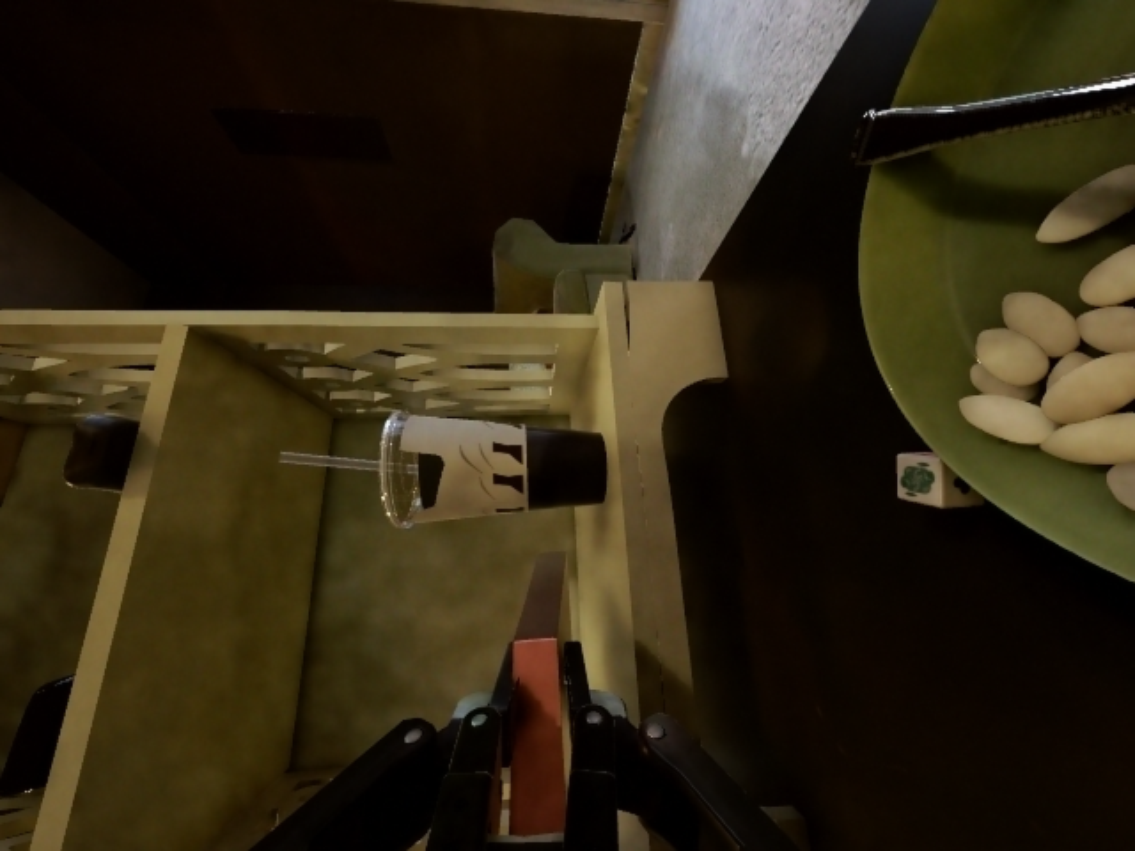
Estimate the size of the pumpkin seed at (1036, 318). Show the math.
Real size ≈ 2.2 cm
Opposite edges: (1005, 297), (1077, 346)
Size in pixels = √((1077 - 1005)² + (346 - 297)²) = 87 px
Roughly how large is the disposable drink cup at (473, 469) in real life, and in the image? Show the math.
Real size ≈ 15.0 cm
Opposite edges: (390, 469), (606, 469)
Size in pixels = 606 - 390 = 216 px
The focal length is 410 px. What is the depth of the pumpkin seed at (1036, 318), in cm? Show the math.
Distance = focal length × real size / size in pixels = 410 × 2.2 / 87 = 10.4 cm
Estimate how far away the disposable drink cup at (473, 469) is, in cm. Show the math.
Distance = focal length × real size / size in pixels = 410 × 15.0 / 216 = 28.5 cm
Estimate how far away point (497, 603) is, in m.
0.47
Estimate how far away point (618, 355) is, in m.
0.29
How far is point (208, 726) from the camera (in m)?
0.30
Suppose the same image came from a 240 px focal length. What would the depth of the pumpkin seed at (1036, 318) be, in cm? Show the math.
Distance = focal length × real size / size in pixels = 240 × 2.2 / 87 = 6.1 cm
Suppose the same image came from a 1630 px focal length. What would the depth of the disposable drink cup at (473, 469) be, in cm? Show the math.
Distance = focal length × real size / size in pixels = 1630 × 15.0 / 216 = 113.2 cm
